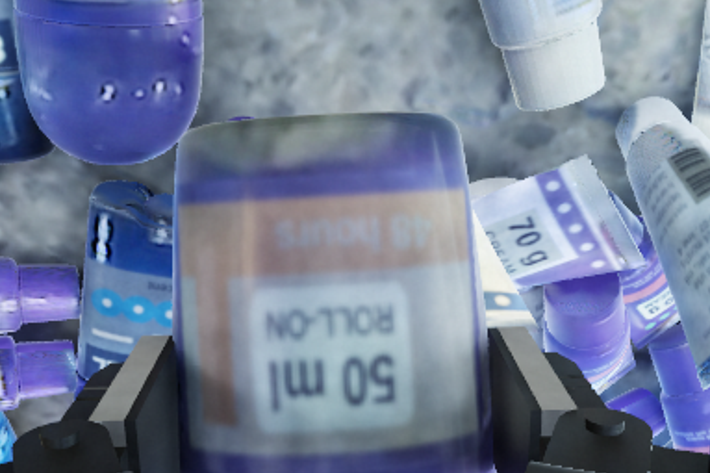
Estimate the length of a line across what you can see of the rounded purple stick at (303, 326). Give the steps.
Real size ≈ 5.3 cm
Edge pixels: (172, 333), (485, 317)
Size in pixels = √((485 − 172)² + (333 − 317)²) = 313 px
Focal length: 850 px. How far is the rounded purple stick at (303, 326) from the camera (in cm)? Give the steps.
Depth = focal length × real size ÷ size in pixels = 850 × 5.3 ÷ 313 = 14.4 cm
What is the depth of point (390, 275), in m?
0.135
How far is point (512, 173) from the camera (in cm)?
33.4
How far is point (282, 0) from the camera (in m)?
0.294
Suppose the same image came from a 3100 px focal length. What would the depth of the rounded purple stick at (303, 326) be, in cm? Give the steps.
Depth = focal length × real size ÷ size in pixels = 3100 × 5.3 ÷ 313 = 52.5 cm
